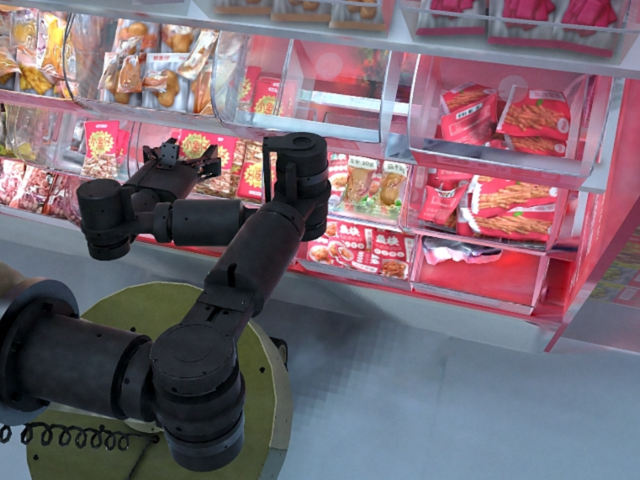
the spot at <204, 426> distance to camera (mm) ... 729
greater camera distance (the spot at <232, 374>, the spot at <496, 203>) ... spot at <496, 203>
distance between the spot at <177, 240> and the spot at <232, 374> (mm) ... 299
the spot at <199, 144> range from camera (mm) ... 1309
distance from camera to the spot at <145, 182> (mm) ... 1147
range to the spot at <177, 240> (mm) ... 989
